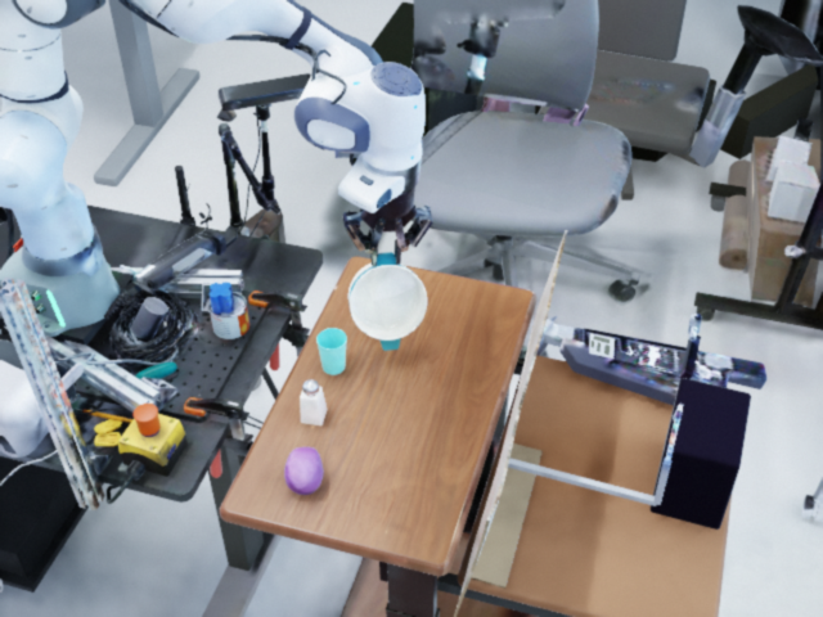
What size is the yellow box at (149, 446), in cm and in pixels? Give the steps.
Actual size ≈ 10.3 cm
Edges: (133, 475), (166, 416)
Apparent size = sqrt((166 - 133)^2 + (475 - 416)^2) = 68 px
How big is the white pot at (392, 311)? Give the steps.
Actual size ≈ 13.0 cm
Edges: (357, 273), (416, 328)
Apparent size = sqrt((416 - 357)^2 + (328 - 273)^2) = 81 px
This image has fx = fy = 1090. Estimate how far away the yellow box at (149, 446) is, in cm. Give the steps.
Depth = focal length * actual size / apparent size = 1090 * 10.3 / 68 = 165.1 cm
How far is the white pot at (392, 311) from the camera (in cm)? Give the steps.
Depth = focal length * actual size / apparent size = 1090 * 13.0 / 81 = 174.9 cm
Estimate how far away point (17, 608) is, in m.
2.317
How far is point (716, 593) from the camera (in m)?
1.621
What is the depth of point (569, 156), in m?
2.652
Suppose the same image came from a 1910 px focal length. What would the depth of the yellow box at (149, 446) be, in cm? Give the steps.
Depth = focal length * actual size / apparent size = 1910 * 10.3 / 68 = 289.3 cm
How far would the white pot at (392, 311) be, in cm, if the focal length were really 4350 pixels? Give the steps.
Depth = focal length * actual size / apparent size = 4350 * 13.0 / 81 = 698.1 cm
